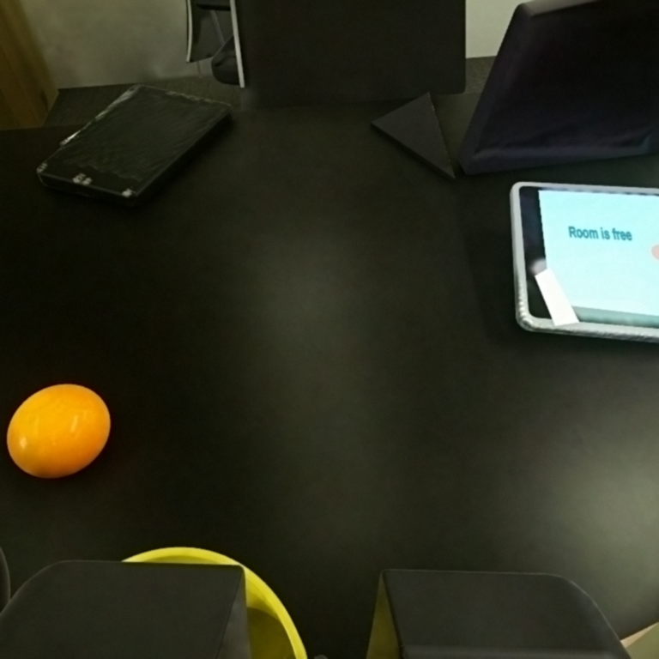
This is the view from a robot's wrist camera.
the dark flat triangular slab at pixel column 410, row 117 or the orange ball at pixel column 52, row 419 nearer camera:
orange ball
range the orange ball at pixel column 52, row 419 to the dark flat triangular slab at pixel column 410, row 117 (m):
0.683
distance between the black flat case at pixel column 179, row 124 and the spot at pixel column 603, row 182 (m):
0.629
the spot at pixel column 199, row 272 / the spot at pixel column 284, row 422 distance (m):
0.232
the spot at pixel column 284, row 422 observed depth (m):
0.463
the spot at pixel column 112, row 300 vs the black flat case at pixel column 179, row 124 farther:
black flat case at pixel column 179, row 124
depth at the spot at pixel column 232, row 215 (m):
0.668
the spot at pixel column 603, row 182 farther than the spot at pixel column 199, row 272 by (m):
0.109
